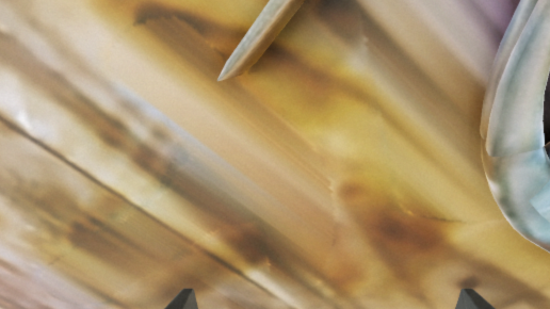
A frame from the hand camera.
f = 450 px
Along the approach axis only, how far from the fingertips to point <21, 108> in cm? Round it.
10 centimetres more.
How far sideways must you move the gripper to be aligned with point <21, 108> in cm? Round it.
From here, 13 centimetres left.
